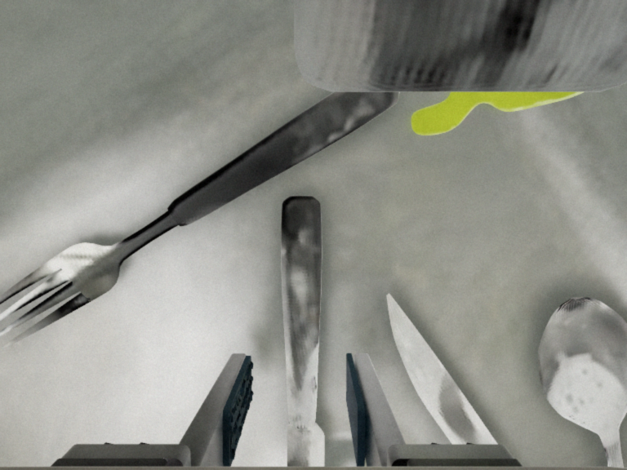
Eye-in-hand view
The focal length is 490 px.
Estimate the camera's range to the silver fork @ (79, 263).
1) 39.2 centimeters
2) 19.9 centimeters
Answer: 2
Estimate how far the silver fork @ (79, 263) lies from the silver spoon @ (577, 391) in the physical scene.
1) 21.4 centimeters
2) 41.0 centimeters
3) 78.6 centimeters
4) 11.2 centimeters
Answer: 1
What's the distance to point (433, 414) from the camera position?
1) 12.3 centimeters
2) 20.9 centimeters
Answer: 2
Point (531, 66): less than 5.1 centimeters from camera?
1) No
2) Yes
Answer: 1
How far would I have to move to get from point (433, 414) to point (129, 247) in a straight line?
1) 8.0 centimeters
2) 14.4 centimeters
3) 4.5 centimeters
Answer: 2
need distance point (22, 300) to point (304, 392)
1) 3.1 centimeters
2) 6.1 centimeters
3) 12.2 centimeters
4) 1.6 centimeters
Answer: 3
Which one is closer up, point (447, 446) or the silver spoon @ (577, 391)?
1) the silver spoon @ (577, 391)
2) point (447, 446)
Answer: 2
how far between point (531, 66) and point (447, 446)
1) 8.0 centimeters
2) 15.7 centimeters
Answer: 1
